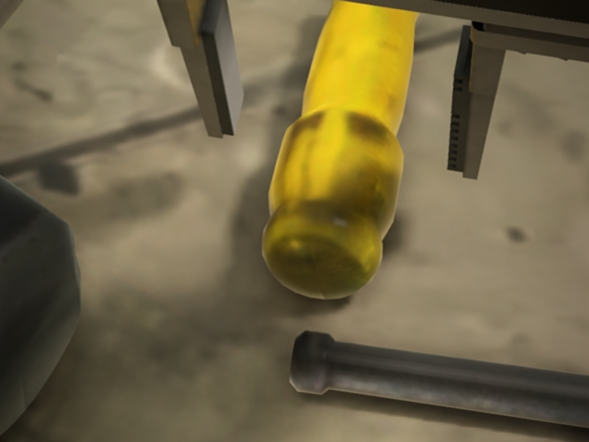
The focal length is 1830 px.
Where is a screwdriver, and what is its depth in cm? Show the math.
Location: (313, 229)
Endpoints: (282, 139), (403, 162)
Apparent size = sqrt((403 - 282)**2 + (162 - 139)**2) = 123 px
True size ~ 3.1 cm
Distance = focal length * true size / apparent size = 1830 * 3.1 / 123 = 46.1 cm
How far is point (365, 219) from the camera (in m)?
0.436
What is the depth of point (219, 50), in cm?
40.8
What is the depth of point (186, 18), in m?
0.384
